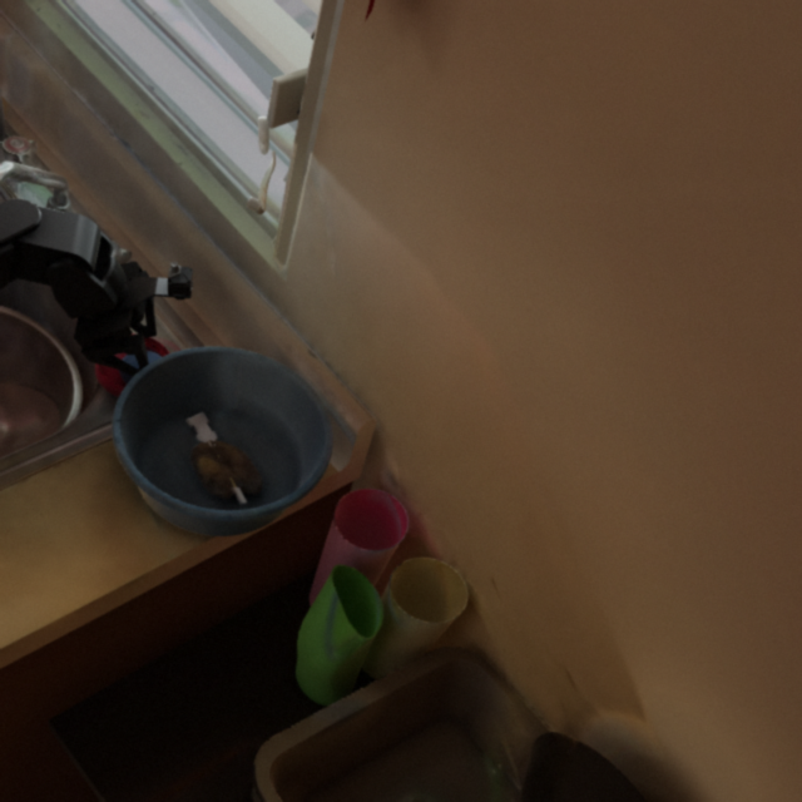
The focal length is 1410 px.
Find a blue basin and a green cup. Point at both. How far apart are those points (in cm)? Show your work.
Blue basin: pixel (277, 406), depth ≈ 162.1 cm
Green cup: pixel (323, 634), depth ≈ 151.3 cm
Offset in the image plane ≈ 25.1 cm
Depth offset = 162.1 - 151.3 = 10.8 cm
Straight-line distance = √(offset in the image plane² + depth offset²) = √(25.1² + 10.8²) = 27.3 cm
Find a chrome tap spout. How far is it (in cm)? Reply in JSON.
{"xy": [57, 183], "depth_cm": 167.6}
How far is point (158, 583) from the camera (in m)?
1.52
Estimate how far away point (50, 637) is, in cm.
144.0
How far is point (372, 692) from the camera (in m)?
1.55
